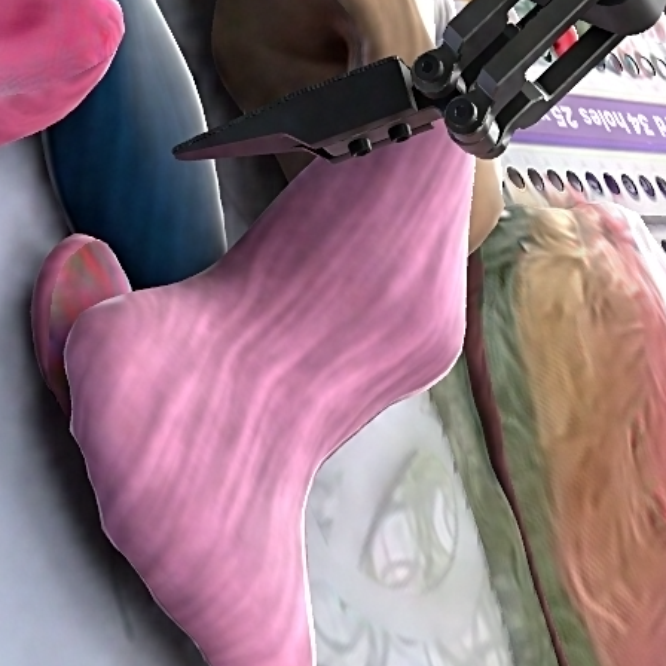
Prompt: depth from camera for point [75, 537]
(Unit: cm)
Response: 64.9

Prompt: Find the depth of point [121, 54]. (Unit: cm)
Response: 70.3

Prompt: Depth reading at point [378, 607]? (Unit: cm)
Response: 76.3

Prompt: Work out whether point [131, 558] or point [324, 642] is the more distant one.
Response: point [324, 642]

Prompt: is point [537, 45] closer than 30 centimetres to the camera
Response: no

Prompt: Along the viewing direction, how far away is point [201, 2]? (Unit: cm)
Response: 80.5

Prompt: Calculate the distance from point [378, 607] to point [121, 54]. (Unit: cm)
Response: 17.5

